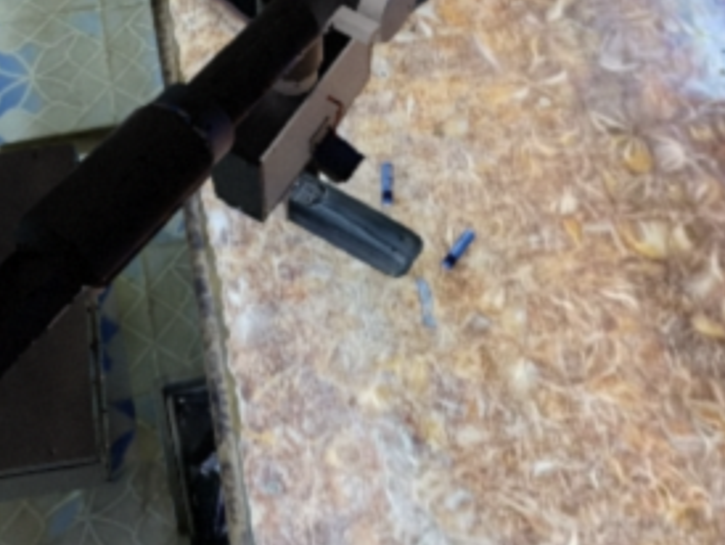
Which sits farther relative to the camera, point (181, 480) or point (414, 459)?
point (181, 480)

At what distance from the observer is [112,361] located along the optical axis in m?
2.11

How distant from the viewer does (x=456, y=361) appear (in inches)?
40.17

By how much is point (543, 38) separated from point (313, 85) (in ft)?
1.27

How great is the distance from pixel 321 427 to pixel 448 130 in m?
0.30

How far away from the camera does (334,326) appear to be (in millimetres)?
1031

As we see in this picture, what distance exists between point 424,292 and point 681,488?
254mm

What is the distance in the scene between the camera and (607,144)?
1117mm

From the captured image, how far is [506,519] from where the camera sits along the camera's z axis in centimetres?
96.3

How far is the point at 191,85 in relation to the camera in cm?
63.4

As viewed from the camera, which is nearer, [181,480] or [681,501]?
[681,501]

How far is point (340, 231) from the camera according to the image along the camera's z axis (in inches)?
38.80

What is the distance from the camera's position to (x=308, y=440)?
98.7cm

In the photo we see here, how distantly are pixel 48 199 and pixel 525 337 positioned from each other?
0.54 m

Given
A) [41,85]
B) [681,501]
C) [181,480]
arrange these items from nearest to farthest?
[681,501] → [181,480] → [41,85]

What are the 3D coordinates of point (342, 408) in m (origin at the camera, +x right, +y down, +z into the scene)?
(-0.017, 0.109, 1.000)

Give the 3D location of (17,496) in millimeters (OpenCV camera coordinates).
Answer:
(-490, 316, 1742)
